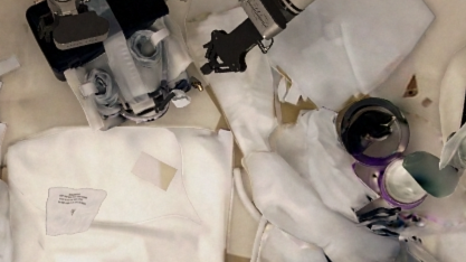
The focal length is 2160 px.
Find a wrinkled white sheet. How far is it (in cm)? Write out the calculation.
Location: (300, 143)
Opposite edges: (296, 121), (372, 201)
Apparent span = √((372 - 296)² + (201 - 121)²) = 110 px
Real span ≈ 20.5 cm
Depth = focal length · real span / apparent span = 2160 · 20.5 / 110 = 402.5 cm
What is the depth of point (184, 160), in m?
3.979
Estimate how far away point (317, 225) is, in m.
3.940
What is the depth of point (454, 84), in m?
3.951
